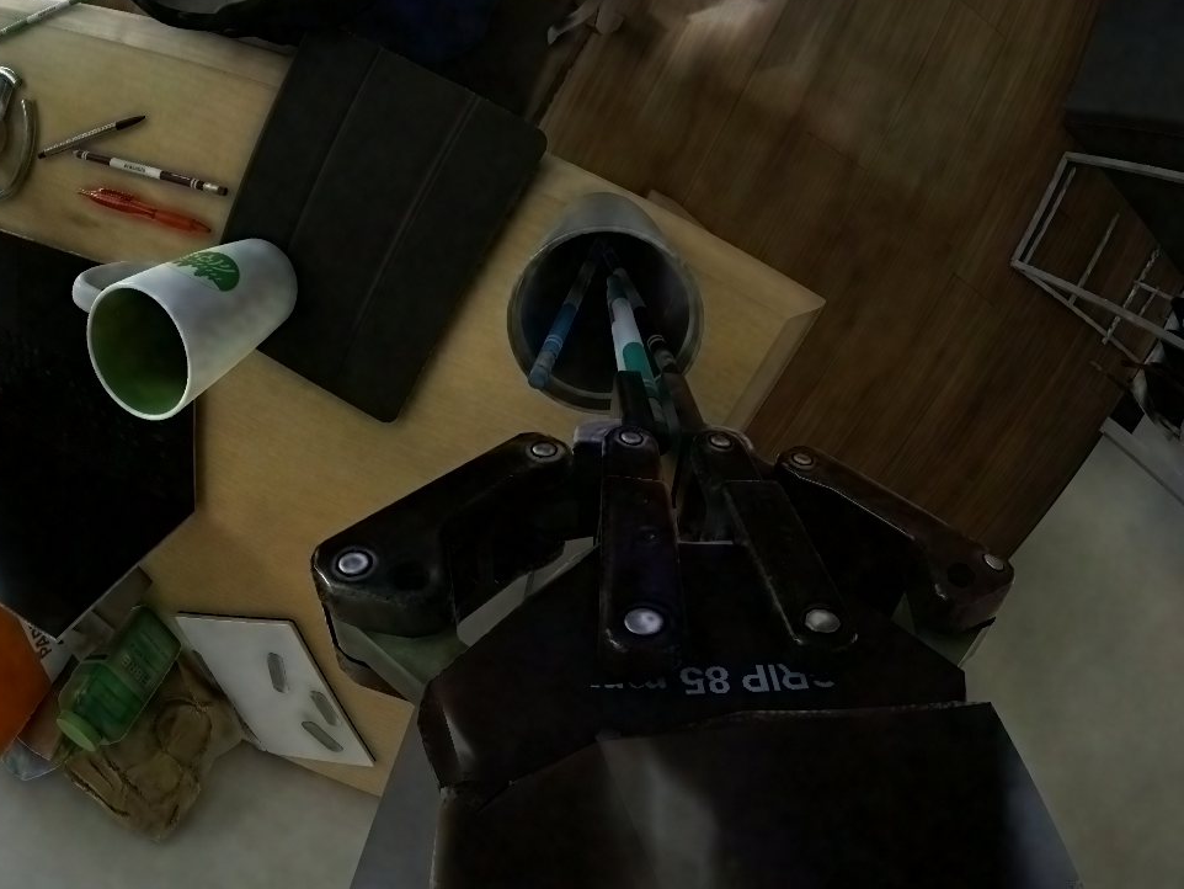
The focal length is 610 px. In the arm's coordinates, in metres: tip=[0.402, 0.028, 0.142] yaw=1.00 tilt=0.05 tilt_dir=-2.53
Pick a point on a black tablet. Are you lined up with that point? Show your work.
Black tablet: at (372, 158)
Going straight down, the gripper lands at: (632, 315)
Offset right in the image: about -0.172 m
Offset up in the image: about 0.053 m
Image right, in the arm's axes = (cos(yaw), sin(yaw)) = (cos(1.00), sin(1.00)) = (0.540, 0.841)
Image up, in the arm's axes = (-sin(yaw), cos(yaw)) = (-0.841, 0.540)
Move = offset right * image right + offset up * image up = -0.172 * (0.540, 0.841) + 0.053 * (-0.841, 0.540) = (-0.137, -0.116) m
Goal = tip + move = (0.402, 0.028) + (-0.137, -0.116) = (0.265, -0.088) m
Distance to move = sqrt((-0.137)^2 + (-0.116)^2) = 0.180 m
Lined up (within 0.02 m)? 0.180 >= 0.02, so no
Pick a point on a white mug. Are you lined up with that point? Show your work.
White mug: at (171, 313)
Going straight down, the gripper lands at: (632, 315)
Offset right in the image: about -0.237 m
Offset up in the image: about -0.014 m
Image right, in the arm's axes = (cos(yaw), sin(yaw)) = (cos(1.00), sin(1.00)) = (0.540, 0.841)
Image up, in the arm's axes = (-sin(yaw), cos(yaw)) = (-0.841, 0.540)
Move = offset right * image right + offset up * image up = -0.237 * (0.540, 0.841) + (-0.014) * (-0.841, 0.540) = (-0.116, -0.207) m
Goal = tip + move = (0.402, 0.028) + (-0.116, -0.207) = (0.286, -0.179) m
Distance to move = sqrt((-0.116)^2 + (-0.207)^2) = 0.237 m
Lined up (within 0.02 m)? 0.237 >= 0.02, so no
